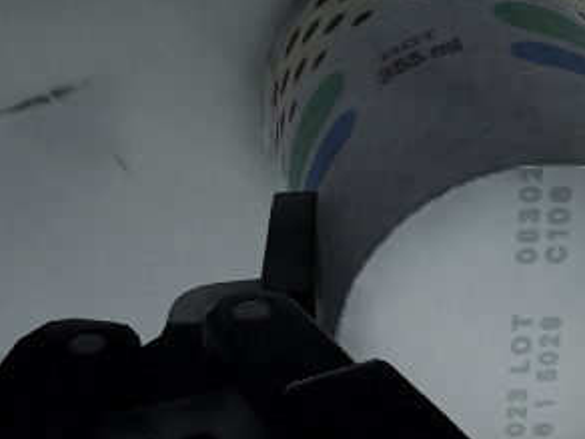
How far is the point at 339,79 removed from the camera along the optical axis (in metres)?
0.183

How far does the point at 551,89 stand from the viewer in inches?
5.84

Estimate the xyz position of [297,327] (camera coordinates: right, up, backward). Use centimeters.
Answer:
(0.1, -1.2, -11.5)

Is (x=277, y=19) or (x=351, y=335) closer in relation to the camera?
(x=351, y=335)

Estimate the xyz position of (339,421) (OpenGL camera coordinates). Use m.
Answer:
(0.004, -0.018, -0.092)

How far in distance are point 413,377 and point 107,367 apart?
55 mm

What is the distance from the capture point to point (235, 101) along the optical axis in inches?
9.74

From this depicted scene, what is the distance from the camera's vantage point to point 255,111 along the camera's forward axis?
24.8cm

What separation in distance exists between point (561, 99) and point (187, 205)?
0.132 metres

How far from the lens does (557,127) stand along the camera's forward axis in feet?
0.449

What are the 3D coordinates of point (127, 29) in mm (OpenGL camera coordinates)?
(-39, 45, -241)

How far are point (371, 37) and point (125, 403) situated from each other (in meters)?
0.095

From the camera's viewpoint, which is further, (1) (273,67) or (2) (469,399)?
(1) (273,67)

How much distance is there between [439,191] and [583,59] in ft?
0.167

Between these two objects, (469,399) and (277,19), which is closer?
(469,399)

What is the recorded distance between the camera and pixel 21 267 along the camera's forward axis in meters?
0.267

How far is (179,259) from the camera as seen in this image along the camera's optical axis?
0.870 ft

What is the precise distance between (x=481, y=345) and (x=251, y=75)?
11.8 cm

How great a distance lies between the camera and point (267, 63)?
0.776 feet

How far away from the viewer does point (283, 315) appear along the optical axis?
118 mm

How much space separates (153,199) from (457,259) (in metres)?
0.131
